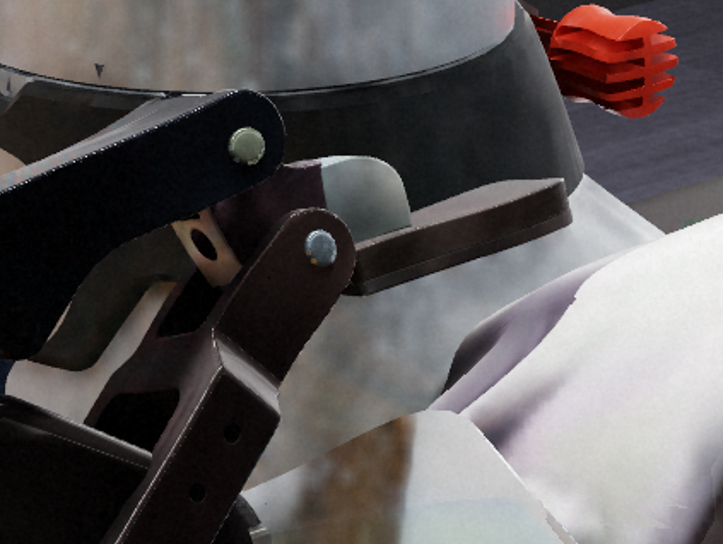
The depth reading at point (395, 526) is 696 millimeters.
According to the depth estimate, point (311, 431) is 920 millimeters from the camera.
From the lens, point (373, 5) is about 908 millimeters away.
